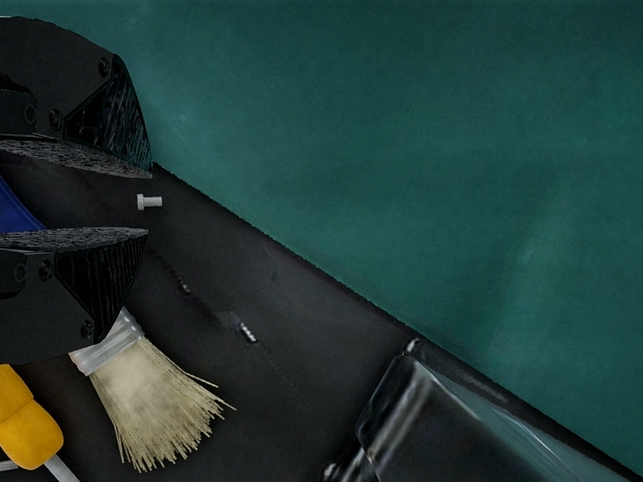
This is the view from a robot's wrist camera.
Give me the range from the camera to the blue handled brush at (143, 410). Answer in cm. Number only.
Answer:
21.5
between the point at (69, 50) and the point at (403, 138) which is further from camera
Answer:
point at (403, 138)
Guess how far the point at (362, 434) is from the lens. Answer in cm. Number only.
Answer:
21.8
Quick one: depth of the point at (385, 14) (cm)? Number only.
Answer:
22.6
